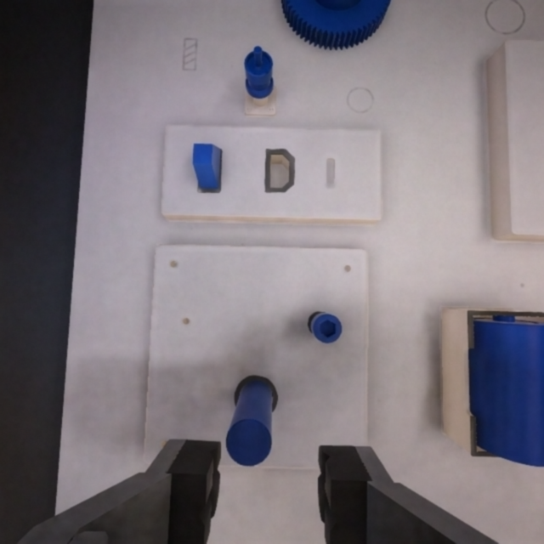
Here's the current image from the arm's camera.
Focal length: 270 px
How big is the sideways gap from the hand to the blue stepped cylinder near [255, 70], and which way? left by 0.008m
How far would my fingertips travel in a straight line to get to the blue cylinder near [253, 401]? ~0.031m
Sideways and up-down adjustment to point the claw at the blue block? left by 0.030m and up by 0.114m
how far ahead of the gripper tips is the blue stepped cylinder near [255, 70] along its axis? ~0.039m
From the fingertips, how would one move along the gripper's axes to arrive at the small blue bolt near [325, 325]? right by 0.025m, up by 0.036m and forward by 0.042m
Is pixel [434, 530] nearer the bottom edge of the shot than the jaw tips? yes
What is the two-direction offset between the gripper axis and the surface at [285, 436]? right by 0.007m and down by 0.020m
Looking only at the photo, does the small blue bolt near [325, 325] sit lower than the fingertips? no
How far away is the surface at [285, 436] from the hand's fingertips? ~0.060m
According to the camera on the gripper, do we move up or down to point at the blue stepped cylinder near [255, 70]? up
